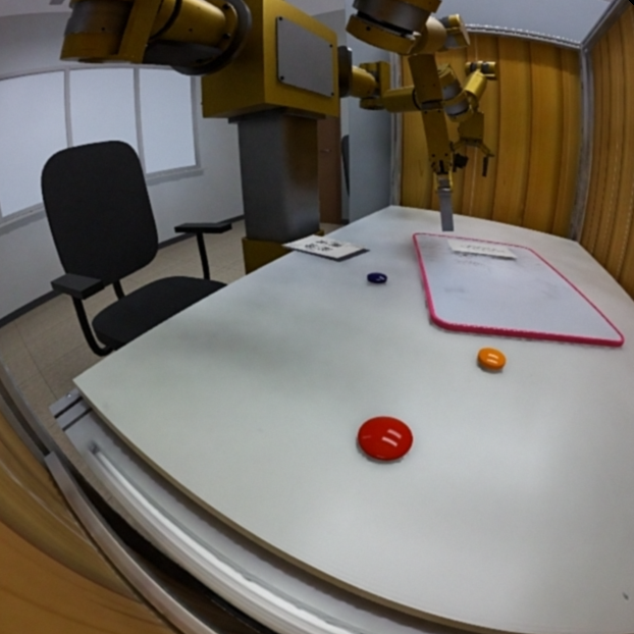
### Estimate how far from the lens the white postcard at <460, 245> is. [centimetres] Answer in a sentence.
The white postcard at <460, 245> has a depth from the camera of 59.5 cm.

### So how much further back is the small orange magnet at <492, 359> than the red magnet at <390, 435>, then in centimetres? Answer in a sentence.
The front-to-back separation from the red magnet at <390, 435> back to the small orange magnet at <492, 359> is 6.5 cm.

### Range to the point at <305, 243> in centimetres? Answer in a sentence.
Along the camera's viewing axis, the point at <305, 243> is 61.9 cm out.

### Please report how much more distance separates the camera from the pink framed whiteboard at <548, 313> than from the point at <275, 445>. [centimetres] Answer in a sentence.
Measured from the camera, the pink framed whiteboard at <548, 313> sits behind the point at <275, 445> by 13.7 cm.

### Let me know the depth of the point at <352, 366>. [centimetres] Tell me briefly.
The point at <352, 366> sits 27.7 cm from the camera.

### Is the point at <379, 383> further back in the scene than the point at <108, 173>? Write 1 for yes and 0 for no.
0

